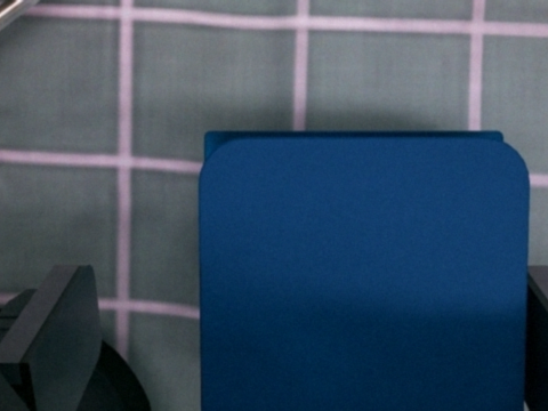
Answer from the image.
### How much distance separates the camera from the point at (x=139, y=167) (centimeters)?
The point at (x=139, y=167) sits about 18.6 cm away.

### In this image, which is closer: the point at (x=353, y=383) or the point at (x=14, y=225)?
Looks like the point at (x=353, y=383).

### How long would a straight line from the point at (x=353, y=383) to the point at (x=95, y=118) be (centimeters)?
Close to 10.2 cm.

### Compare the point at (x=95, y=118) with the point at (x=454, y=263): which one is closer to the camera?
The point at (x=454, y=263).

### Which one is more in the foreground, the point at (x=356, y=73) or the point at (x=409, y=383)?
Should be the point at (x=409, y=383).

